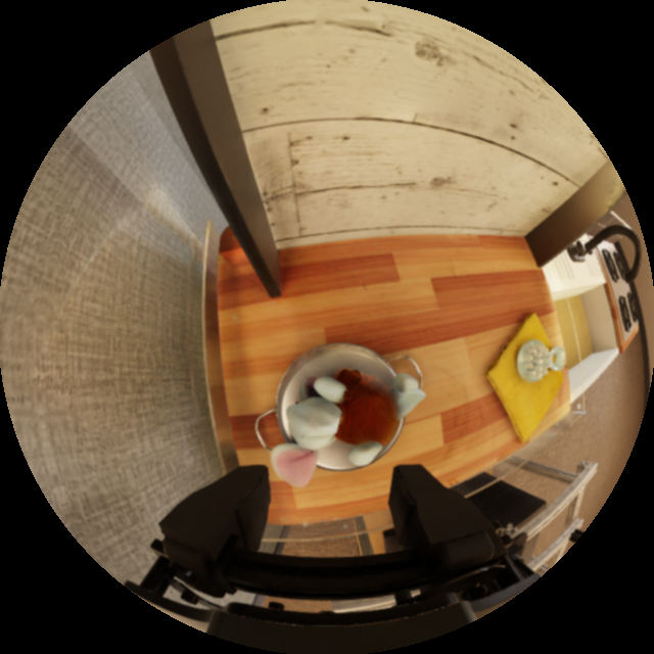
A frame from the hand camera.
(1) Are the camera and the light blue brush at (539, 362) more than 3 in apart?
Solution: Yes
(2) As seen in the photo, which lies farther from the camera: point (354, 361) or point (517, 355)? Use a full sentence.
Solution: In terms of distance to the camera, between point (354, 361) and point (517, 355) the larger belongs to point (517, 355).
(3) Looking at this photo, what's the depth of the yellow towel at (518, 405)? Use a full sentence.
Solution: The camera depth at the yellow towel at (518, 405) is 6.0 in.
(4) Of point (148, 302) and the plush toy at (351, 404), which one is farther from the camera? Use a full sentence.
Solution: Between point (148, 302) and the plush toy at (351, 404), the one that lies farther from the camera is point (148, 302).
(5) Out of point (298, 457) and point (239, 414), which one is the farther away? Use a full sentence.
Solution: Of point (298, 457) and point (239, 414), the camera is farther from point (239, 414).
